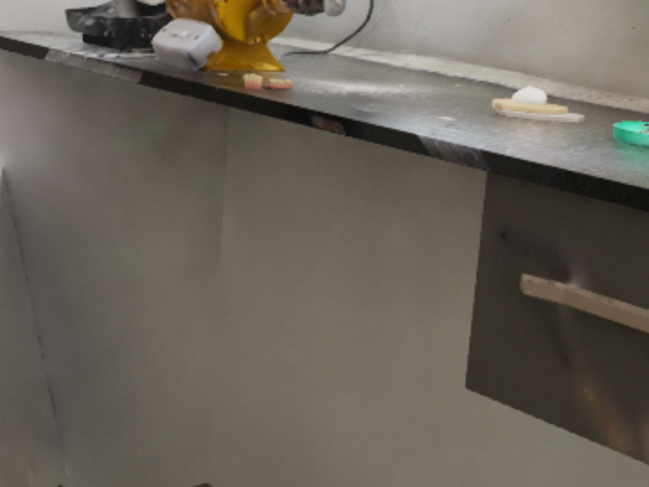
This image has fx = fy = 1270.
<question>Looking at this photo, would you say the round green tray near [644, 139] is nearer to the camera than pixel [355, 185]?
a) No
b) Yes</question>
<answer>b)</answer>
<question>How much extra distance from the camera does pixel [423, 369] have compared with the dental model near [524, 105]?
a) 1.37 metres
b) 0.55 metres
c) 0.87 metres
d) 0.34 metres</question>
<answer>b)</answer>
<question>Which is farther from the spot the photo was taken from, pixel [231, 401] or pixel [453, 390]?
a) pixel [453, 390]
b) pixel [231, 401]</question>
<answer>b)</answer>
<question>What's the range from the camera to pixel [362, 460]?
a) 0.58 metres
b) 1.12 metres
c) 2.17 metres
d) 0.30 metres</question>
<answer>c)</answer>
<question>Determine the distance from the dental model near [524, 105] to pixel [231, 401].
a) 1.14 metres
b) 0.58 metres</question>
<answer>a)</answer>
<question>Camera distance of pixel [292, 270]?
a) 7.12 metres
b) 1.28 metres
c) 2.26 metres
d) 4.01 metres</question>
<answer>c)</answer>
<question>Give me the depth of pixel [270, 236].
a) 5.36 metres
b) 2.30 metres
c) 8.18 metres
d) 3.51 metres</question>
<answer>b)</answer>
